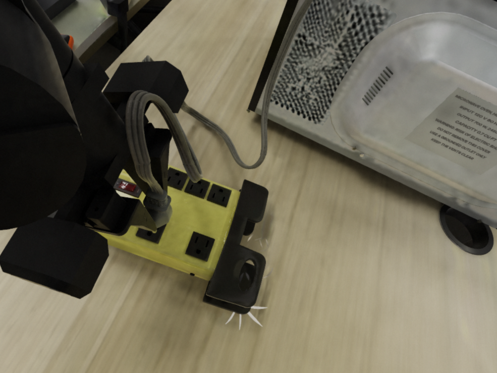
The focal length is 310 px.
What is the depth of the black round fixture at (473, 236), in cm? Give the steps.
Physical span ≈ 9.3 cm
Edge pixels: (439, 220), (492, 246)
Apparent span = √((492 − 439)² + (246 − 220)²) = 59 px
Depth = focal length × physical span ÷ apparent span = 310 × 9.3 ÷ 59 = 48.9 cm
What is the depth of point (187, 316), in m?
0.341
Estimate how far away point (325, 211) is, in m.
0.448
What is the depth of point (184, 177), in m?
0.374
